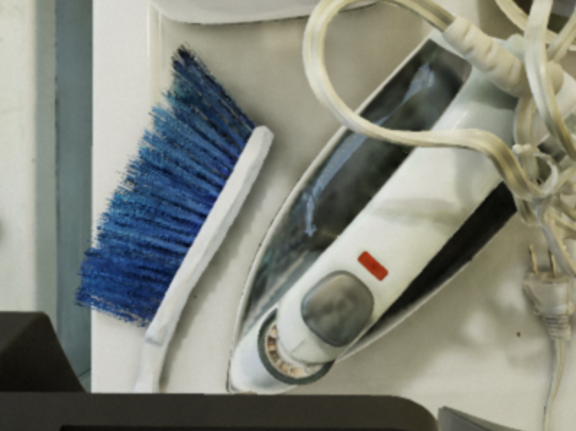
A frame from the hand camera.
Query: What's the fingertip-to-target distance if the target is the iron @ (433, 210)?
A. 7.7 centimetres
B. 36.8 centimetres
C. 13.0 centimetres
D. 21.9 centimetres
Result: A. 7.7 centimetres
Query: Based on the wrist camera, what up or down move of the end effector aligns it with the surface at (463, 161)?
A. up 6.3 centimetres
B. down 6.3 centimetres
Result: A. up 6.3 centimetres
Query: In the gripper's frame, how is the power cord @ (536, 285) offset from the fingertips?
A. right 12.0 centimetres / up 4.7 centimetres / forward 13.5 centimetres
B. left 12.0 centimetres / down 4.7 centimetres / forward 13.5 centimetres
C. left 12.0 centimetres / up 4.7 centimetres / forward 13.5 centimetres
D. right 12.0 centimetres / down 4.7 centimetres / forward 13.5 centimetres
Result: D. right 12.0 centimetres / down 4.7 centimetres / forward 13.5 centimetres
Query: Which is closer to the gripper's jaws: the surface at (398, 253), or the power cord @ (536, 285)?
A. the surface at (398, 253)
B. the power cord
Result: A. the surface at (398, 253)
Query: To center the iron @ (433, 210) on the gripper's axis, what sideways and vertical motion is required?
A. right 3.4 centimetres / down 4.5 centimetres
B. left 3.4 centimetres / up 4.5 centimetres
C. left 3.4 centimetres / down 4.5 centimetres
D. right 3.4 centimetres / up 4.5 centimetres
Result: D. right 3.4 centimetres / up 4.5 centimetres
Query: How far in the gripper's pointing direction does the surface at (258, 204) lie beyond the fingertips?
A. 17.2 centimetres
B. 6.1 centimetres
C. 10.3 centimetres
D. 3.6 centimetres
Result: A. 17.2 centimetres
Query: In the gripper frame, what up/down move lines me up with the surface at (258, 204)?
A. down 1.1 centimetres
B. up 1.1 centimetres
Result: A. down 1.1 centimetres
